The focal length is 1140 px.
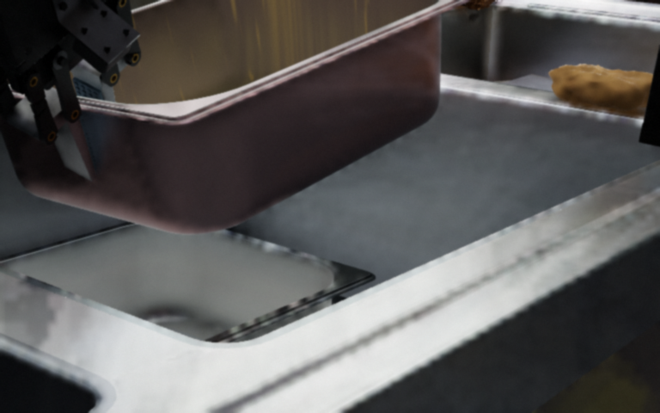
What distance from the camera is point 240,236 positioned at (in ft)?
3.41

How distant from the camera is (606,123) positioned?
86.2cm

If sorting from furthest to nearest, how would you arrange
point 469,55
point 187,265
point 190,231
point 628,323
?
1. point 469,55
2. point 187,265
3. point 190,231
4. point 628,323

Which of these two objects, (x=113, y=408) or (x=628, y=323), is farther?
(x=628, y=323)

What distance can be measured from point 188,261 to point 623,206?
54.9 centimetres

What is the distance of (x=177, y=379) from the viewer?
1.301ft

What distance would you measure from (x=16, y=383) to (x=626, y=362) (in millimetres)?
451

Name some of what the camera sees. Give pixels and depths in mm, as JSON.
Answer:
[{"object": "orange-brown sponge", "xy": [631, 88], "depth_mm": 852}]

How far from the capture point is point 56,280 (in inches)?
39.37

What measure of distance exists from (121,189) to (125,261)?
35.4 cm

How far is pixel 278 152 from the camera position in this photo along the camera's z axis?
0.72m

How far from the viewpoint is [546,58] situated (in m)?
1.50

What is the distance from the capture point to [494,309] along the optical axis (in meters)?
0.43

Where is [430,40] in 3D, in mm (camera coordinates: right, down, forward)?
(73, -120, 818)

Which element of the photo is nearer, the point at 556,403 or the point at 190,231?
the point at 556,403

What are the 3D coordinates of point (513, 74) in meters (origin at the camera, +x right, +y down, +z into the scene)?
(0.249, -0.179, 1.541)

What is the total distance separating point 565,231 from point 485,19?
100.0 centimetres

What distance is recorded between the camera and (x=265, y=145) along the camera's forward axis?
2.318ft
